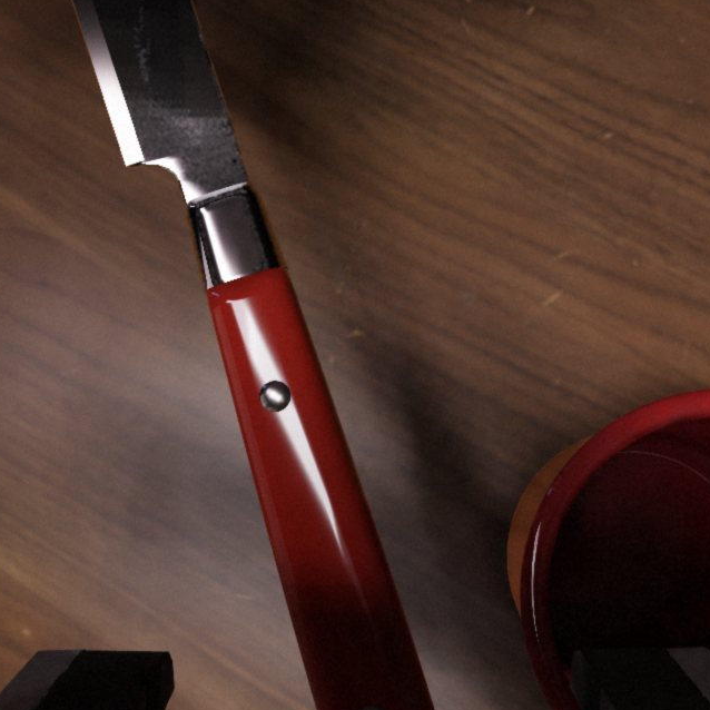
Q: dist the spot at (120, 72) to the knife near (170, 110) (millimeters)? Reply in plain English.
A: A string stretched from the spot at (120, 72) to the knife near (170, 110) would measure 10 mm.
Q: Where along the depth axis is the knife near (170, 110), counting from the camera (millimeters)? Reply in plain English.
A: The picture puts the knife near (170, 110) at a depth of 121 mm.
Q: How far away from the viewer does the spot at (115, 416) sit (millimeters)? Reply in plain English.
A: In camera coordinates, the spot at (115, 416) has a depth of 258 mm.
Q: Find the distance between the spot at (650, 226) and the camera. Report lengths in millimeters. Reply in plain English.
A: From the viewpoint of this photo, the spot at (650, 226) is 252 mm away.
